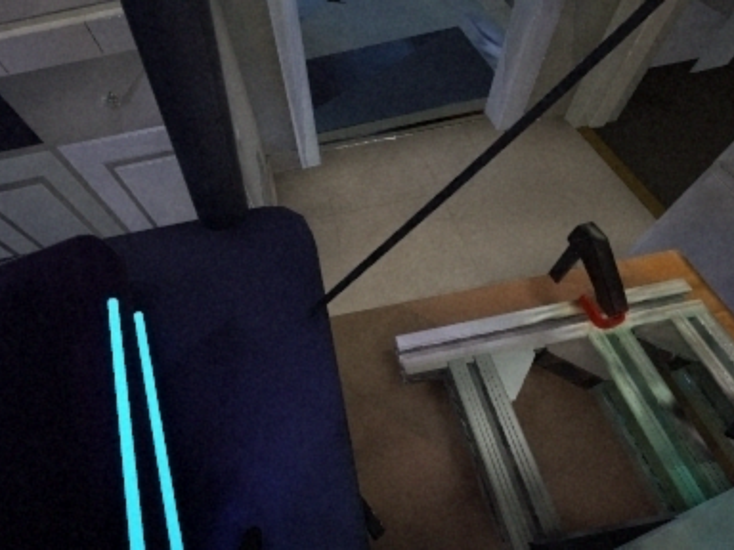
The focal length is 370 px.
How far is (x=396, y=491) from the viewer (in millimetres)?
312

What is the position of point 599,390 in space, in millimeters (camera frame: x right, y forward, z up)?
(198, 345, -100)

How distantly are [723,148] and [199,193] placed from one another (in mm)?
2165

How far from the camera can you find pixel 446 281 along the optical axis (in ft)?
4.431

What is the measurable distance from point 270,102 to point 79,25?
88.3 cm

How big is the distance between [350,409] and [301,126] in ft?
4.533

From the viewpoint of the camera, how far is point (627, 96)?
1.679m

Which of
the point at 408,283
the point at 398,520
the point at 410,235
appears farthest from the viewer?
the point at 410,235

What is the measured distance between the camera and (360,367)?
1.203 feet

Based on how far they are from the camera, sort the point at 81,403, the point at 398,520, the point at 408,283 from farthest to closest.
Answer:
the point at 408,283 → the point at 398,520 → the point at 81,403

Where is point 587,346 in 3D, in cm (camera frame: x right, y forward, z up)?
(18.6, 34.1, -6.2)

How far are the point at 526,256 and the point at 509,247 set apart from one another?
6.7cm

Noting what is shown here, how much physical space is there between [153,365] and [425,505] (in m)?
0.253

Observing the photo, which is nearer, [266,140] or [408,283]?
[408,283]

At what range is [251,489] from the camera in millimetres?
141

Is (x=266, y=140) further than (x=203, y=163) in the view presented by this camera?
Yes

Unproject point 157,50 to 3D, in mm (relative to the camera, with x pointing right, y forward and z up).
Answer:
(-77, 127, 82)

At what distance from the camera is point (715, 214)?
25.39 inches

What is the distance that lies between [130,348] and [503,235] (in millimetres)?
1449

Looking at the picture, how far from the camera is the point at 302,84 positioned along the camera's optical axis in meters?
1.350

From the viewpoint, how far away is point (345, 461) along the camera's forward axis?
0.148 m

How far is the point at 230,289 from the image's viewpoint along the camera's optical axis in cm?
18.8

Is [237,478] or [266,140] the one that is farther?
[266,140]
